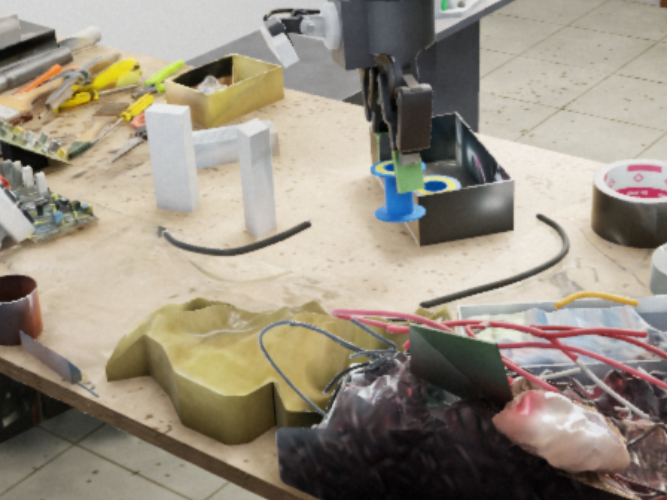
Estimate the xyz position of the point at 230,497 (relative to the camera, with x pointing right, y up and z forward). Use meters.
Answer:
(-0.174, -0.417, 2.195)

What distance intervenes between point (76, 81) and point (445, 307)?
74.5cm

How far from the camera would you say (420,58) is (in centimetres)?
190.6

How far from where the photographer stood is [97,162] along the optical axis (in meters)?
1.505

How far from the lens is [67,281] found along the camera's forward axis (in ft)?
4.137

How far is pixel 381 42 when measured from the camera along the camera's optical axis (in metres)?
1.131

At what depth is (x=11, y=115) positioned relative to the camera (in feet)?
5.255

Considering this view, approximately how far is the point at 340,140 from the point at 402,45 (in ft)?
1.314

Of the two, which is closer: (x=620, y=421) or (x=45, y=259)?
(x=620, y=421)

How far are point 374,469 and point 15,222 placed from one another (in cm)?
57.0

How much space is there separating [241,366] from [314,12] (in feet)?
1.138

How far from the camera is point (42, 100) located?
5.531 ft

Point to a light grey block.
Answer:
(174, 151)

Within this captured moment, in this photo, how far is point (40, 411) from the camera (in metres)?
2.393

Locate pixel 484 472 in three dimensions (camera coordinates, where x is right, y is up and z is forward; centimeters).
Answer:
(9.6, -14.2, 83.9)

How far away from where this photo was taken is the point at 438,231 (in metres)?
1.286
